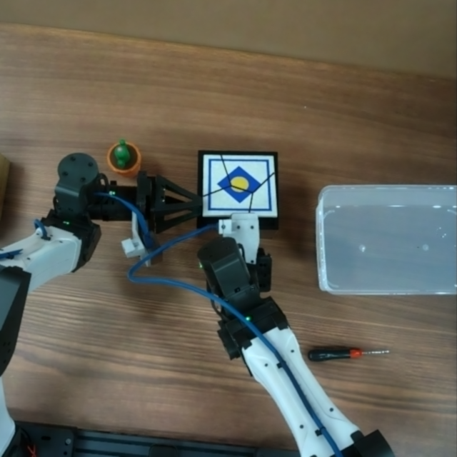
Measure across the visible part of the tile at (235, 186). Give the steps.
True size ≈ 11.9 cm
Opposite edges: (203, 186), (274, 186)
Apparent size = 274 - 203 = 71 px
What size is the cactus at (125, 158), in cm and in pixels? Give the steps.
True size ≈ 6.3 cm
Opposite edges: (110, 149), (139, 167)
Apparent size = √((139 - 110)² + (167 - 149)²) = 34 px
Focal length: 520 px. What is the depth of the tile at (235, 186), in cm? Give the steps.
Distance from the camera = focal length × true size / apparent size = 520 × 11.9 / 71 = 87.2 cm
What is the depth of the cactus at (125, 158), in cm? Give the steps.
Distance from the camera = focal length × true size / apparent size = 520 × 6.3 / 34 = 96.4 cm
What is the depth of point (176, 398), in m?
0.90
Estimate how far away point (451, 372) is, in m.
0.93
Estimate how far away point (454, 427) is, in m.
0.91
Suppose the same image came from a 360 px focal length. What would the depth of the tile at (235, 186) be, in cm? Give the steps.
Distance from the camera = focal length × true size / apparent size = 360 × 11.9 / 71 = 60.3 cm
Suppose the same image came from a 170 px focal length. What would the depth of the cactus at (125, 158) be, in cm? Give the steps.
Distance from the camera = focal length × true size / apparent size = 170 × 6.3 / 34 = 31.5 cm
